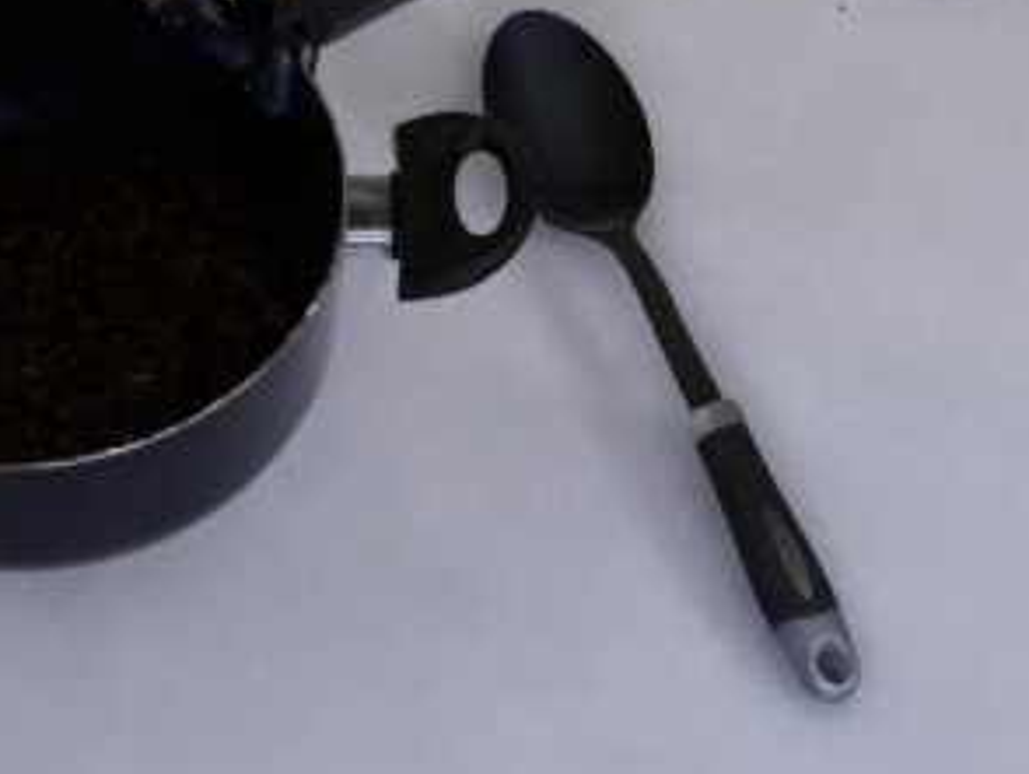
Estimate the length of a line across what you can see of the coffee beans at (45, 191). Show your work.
Real span ≈ 3.9 cm
Opposite edges: (28, 220), (76, 143)
Span in pixels = √((76 − 28)² + (220 − 143)²) = 91 px
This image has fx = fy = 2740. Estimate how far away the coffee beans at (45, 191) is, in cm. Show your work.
Distance = focal length × real span / span in pixels = 2740 × 3.9 / 91 = 117.4 cm
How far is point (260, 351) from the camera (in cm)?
109.5
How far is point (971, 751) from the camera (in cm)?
106.2
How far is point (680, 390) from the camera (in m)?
1.13
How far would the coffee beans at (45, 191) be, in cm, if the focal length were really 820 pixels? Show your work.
Distance = focal length × real span / span in pixels = 820 × 3.9 / 91 = 35.1 cm
